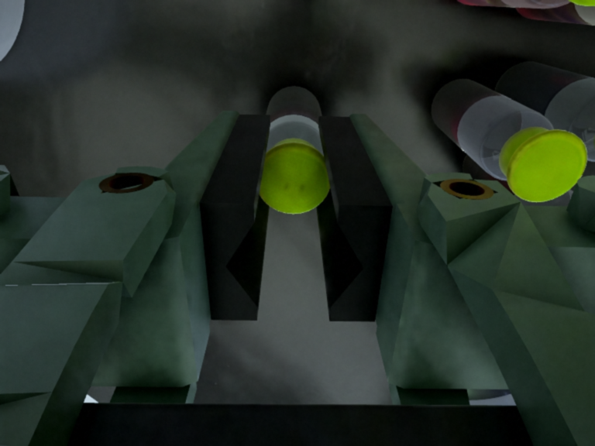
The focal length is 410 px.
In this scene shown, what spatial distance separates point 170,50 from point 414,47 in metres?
0.078

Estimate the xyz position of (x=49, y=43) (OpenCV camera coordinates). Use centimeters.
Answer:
(-7.9, -5.7, 13.0)

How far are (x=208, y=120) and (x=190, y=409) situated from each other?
127mm

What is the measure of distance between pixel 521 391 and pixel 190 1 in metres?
0.134

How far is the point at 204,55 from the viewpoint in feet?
0.433

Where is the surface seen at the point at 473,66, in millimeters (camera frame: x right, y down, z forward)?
(58, -51, 134)

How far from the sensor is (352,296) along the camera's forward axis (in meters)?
0.065

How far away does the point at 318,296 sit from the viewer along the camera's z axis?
18.0cm

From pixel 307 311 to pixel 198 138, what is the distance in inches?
4.80

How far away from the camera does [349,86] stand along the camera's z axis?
0.449ft

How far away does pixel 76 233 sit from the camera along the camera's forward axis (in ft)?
0.122

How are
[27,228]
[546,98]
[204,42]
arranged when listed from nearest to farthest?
1. [27,228]
2. [546,98]
3. [204,42]

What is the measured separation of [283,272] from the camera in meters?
0.174

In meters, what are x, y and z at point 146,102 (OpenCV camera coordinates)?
(-0.051, -0.041, 0.139)

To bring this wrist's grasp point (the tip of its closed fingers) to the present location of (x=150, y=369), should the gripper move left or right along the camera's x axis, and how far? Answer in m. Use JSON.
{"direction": "left", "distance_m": 0.019}

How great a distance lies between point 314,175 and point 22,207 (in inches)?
2.09

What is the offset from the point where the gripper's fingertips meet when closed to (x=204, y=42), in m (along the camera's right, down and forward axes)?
(-0.029, -0.042, 0.027)

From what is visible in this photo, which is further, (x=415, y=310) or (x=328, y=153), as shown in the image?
(x=328, y=153)

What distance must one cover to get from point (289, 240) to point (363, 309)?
0.101m

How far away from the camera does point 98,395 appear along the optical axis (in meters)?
1.009

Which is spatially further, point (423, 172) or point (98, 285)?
point (423, 172)

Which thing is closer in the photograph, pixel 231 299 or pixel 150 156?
pixel 231 299

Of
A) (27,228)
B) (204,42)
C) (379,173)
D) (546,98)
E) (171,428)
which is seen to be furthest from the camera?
(204,42)

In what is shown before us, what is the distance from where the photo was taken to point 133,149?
0.147m

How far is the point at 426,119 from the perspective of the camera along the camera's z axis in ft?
0.466

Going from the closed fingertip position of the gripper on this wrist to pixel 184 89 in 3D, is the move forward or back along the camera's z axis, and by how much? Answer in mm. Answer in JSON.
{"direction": "forward", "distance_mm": 34}

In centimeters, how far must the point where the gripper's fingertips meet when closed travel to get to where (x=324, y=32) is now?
5.2
